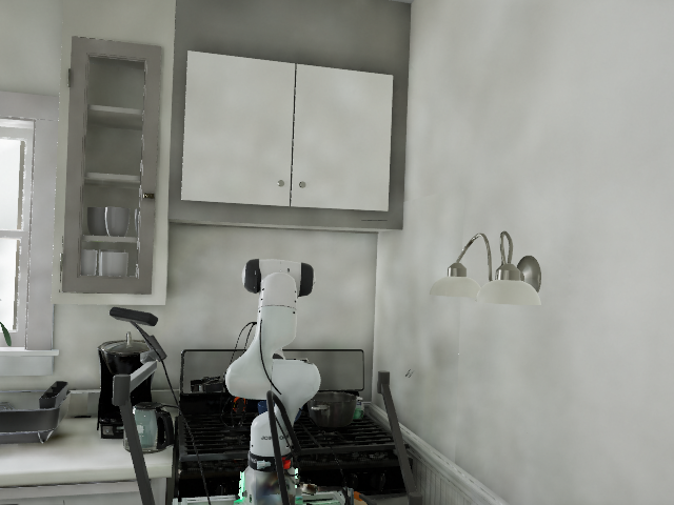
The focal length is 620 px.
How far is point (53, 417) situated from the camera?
6.875ft

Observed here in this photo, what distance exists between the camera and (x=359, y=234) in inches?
108.16

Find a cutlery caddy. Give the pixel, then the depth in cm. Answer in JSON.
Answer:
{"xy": [54, 396], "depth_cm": 218.7}

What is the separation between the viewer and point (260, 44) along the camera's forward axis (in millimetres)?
2322

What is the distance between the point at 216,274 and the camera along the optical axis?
2594 millimetres

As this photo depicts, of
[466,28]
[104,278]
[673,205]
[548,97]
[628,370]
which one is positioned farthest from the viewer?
[104,278]

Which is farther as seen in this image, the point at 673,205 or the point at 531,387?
the point at 531,387

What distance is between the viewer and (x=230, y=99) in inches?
90.23

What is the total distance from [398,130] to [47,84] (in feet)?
4.56

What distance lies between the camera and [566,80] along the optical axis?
1.42 m

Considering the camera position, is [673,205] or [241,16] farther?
[241,16]

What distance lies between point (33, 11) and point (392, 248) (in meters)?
1.70

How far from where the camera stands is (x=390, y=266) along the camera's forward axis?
258.4cm

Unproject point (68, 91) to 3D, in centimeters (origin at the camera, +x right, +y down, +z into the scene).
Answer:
(-92.9, -56.1, 216.0)

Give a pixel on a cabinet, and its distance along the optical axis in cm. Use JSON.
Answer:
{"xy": [127, 107], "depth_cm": 220.8}

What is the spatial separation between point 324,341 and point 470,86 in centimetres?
129.3

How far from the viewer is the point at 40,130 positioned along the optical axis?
7.933ft

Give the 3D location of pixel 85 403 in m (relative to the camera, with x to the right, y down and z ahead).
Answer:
(-0.987, 0.594, 2.448)

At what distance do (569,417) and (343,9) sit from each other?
1.75m
